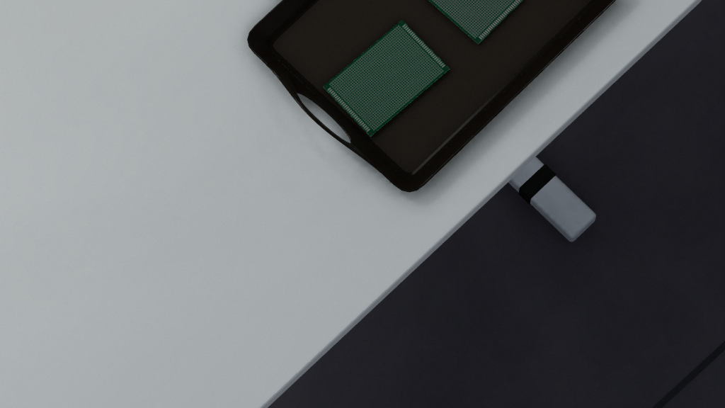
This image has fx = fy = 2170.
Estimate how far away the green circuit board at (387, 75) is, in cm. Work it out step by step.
Actual size ≈ 12.0 cm
Edge pixels: (346, 111), (425, 44)
Size in the image = √((425 − 346)² + (111 − 44)²) = 104 px
Depth = focal length × actual size ÷ size in the image = 2170 × 12.0 ÷ 104 = 250.4 cm
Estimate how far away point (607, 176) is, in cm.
332.0
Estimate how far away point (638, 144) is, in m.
3.335
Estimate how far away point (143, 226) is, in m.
2.412
